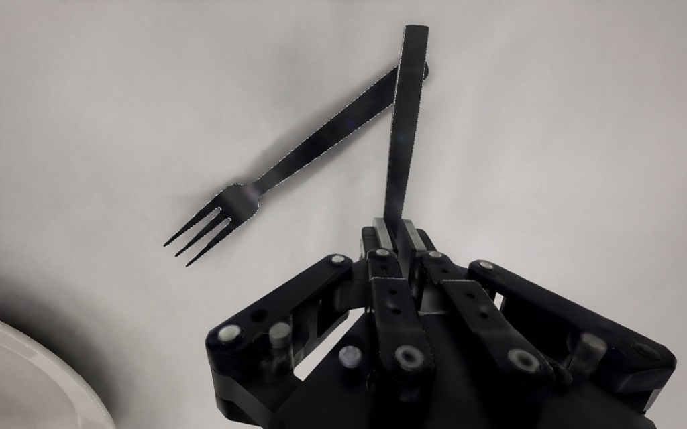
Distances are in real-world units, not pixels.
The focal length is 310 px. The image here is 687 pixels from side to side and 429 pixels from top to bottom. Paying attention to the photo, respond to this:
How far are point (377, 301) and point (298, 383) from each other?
29 millimetres

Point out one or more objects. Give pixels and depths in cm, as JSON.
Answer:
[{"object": "fork", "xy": [371, 104], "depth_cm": 17.6}, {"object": "knife", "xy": [402, 110], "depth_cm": 14.0}]

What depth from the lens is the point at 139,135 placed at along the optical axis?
188 mm

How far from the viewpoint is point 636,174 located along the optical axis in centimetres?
19.6

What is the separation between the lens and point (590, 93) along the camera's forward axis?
0.18 meters

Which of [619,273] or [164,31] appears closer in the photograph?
[164,31]

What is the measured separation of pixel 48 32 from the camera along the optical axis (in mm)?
167

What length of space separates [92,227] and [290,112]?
0.16 metres

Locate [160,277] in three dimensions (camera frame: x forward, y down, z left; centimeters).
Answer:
(22.8, 4.7, 13.7)

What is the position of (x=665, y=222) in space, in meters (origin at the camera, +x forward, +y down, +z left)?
(0.209, 0.005, -0.220)

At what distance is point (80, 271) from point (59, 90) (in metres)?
0.13

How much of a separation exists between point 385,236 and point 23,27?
22.5 cm

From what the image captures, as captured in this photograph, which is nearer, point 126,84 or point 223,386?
point 223,386

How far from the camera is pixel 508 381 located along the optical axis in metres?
0.07

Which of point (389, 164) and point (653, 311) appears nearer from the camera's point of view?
point (389, 164)

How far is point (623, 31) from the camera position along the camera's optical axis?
166 mm

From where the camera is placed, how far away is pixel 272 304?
0.09m

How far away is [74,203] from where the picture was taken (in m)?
0.21
